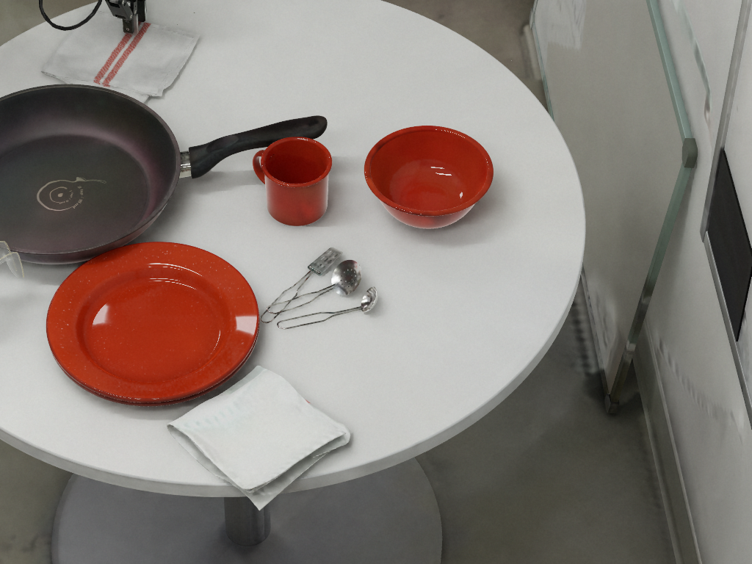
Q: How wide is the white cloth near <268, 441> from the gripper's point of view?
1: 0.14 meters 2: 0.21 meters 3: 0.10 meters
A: 1: 0.14 meters
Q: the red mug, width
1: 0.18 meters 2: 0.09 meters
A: 2: 0.09 meters
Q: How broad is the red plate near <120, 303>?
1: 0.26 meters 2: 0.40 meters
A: 1: 0.26 meters
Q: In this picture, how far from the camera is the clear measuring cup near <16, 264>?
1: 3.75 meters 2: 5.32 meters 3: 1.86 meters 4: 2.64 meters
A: 4: 2.64 meters
